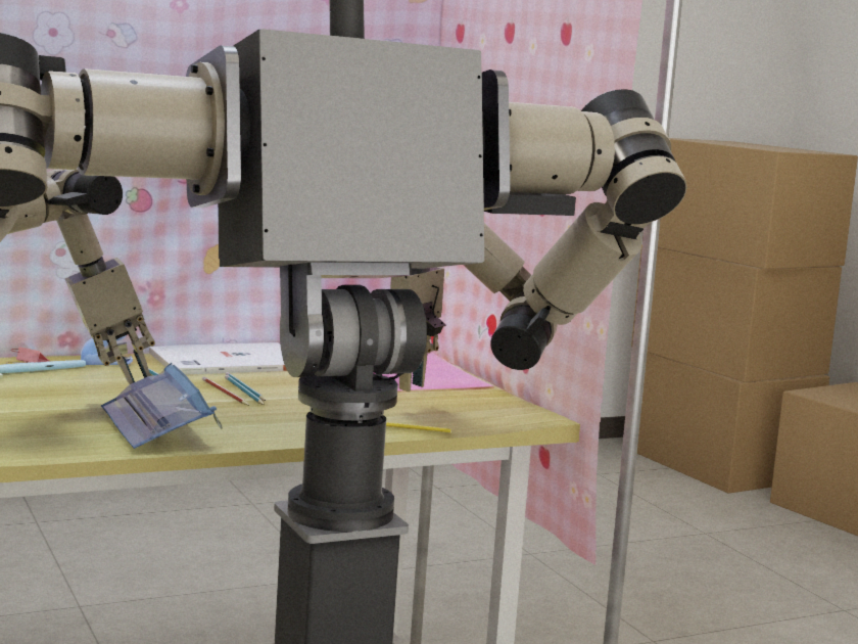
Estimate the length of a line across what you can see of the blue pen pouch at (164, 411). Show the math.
Real size ≈ 12.5 cm
Edge pixels: (122, 434), (201, 393)
Size in pixels = √((201 − 122)² + (434 − 393)²) = 89 px
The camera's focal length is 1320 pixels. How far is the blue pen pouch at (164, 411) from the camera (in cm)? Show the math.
Distance = focal length × real size / size in pixels = 1320 × 12.5 / 89 = 185.4 cm
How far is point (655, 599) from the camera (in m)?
3.380
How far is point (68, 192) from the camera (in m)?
1.798
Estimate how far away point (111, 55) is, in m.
2.233
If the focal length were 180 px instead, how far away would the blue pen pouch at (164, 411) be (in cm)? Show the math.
Distance = focal length × real size / size in pixels = 180 × 12.5 / 89 = 25.3 cm
